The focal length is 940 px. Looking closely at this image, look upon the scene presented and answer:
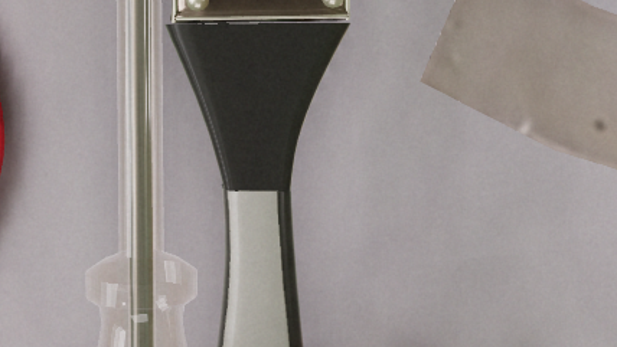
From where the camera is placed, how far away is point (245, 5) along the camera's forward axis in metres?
0.134

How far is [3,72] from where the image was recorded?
167 millimetres

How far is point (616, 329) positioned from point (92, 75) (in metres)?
0.111

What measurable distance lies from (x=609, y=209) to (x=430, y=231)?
0.034 metres

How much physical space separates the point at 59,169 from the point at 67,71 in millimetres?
18

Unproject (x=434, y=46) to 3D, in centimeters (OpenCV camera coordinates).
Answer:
(2.3, -2.3, 17.6)

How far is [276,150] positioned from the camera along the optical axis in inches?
5.47

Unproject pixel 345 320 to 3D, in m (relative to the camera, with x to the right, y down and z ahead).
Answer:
(0.007, 0.028, 0.181)

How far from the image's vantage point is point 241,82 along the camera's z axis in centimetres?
13.6

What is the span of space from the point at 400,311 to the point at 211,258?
0.038m

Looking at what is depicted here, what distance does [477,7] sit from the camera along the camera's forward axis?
0.578ft

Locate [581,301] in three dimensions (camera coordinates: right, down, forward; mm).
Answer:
(52, 25, 187)

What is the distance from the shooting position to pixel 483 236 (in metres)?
0.182

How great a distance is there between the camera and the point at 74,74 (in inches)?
6.64

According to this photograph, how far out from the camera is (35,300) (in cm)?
17.3

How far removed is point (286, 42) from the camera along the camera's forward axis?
13.6cm
